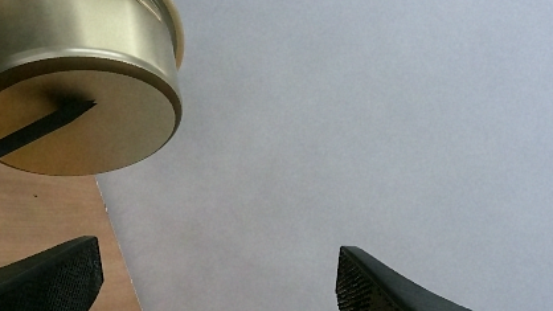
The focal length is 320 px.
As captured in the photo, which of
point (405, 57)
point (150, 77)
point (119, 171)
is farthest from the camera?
point (119, 171)

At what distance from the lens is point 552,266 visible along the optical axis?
0.294 metres

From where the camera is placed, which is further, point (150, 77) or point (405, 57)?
point (405, 57)

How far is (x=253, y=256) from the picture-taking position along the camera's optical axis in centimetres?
38.0

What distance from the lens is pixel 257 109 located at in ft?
1.384

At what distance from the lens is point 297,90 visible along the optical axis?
409 millimetres

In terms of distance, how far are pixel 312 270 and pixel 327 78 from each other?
0.733ft

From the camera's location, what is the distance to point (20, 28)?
0.490ft

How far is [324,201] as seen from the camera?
0.367 m

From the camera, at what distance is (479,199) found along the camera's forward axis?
0.323m

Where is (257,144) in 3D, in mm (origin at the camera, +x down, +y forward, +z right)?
(-10, 411, -30)

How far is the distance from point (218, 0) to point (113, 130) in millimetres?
337

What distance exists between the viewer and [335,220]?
0.359 metres

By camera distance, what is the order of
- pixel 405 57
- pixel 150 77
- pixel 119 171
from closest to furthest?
1. pixel 150 77
2. pixel 405 57
3. pixel 119 171

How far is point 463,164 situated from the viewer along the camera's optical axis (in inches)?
13.13

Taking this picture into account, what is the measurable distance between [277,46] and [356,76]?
111mm

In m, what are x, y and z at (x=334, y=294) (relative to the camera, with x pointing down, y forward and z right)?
(0.155, 0.342, 0.059)

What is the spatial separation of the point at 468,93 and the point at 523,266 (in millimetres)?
168

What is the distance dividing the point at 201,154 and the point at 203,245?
12.5cm

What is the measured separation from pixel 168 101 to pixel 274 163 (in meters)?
0.206

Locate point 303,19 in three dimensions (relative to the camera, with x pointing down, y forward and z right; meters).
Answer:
(-0.162, 0.427, 0.026)
